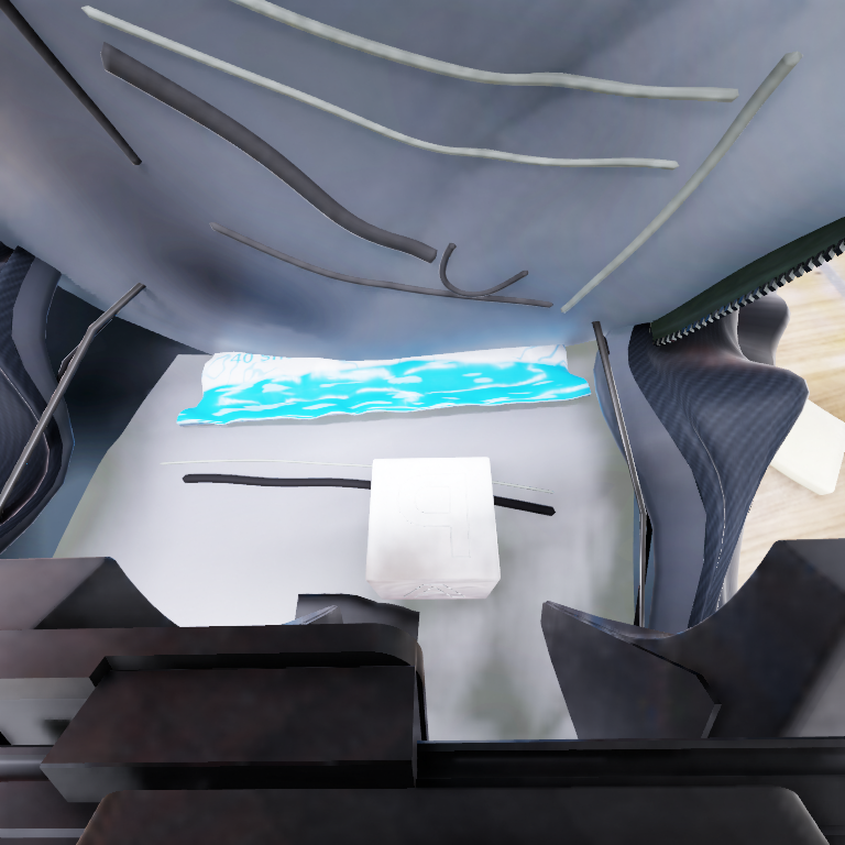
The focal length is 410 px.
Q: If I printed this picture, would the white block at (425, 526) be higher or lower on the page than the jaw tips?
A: In the picture, the white block at (425, 526) appears higher than the jaw tips.
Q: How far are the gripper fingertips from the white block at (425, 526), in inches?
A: I'd put it at 1.3 inches.
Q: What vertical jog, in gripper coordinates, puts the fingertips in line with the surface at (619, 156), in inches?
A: You'd move 5.7 inches up.
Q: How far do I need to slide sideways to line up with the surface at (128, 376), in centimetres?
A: Something like 18.3 centimetres to the left.
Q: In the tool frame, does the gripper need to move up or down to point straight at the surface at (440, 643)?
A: You'd move down.
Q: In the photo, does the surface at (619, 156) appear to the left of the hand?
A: Nope
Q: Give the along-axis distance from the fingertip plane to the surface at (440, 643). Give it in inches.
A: Around 1.0 inches forward.
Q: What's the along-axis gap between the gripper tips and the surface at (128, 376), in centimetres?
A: 12.2 centimetres along the approach axis.
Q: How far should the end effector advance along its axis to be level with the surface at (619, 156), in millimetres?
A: I'd say 13 millimetres.
